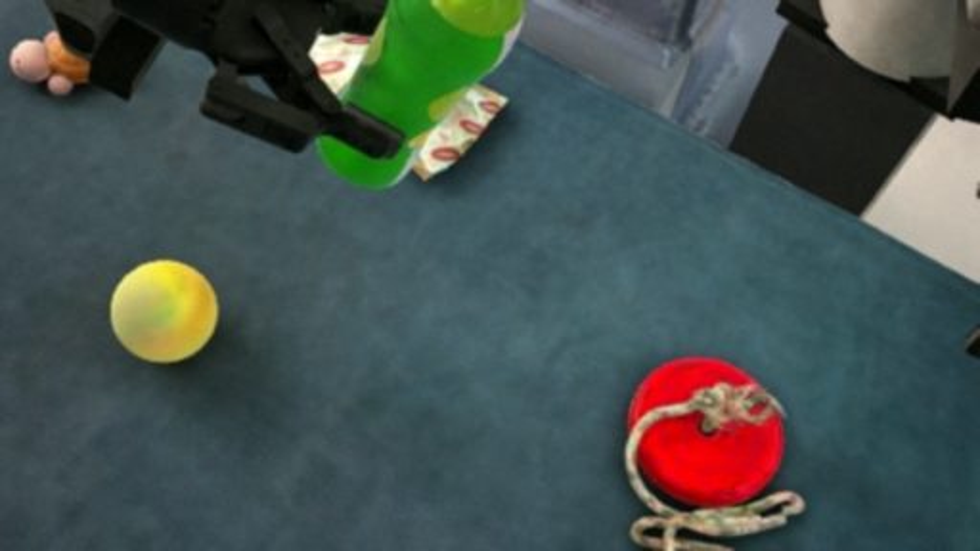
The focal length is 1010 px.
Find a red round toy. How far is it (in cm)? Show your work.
Location: (747, 416)
Edge pixels: (626, 454), (780, 454)
Apparent size = 780 − 626 = 154 px
Physical size ≈ 9.8 cm
Distance from the camera = focal length × physical size / apparent size = 1010 × 9.8 / 154 = 64.3 cm
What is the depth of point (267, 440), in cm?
63.5
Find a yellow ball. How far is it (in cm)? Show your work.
Location: (150, 320)
Edge pixels: (127, 348), (200, 274)
Apparent size = √((200 − 127)² + (348 − 274)²) = 104 px
Physical size ≈ 6.2 cm
Distance from the camera = focal length × physical size / apparent size = 1010 × 6.2 / 104 = 60.2 cm
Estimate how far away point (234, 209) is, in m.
0.72
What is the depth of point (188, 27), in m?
0.53
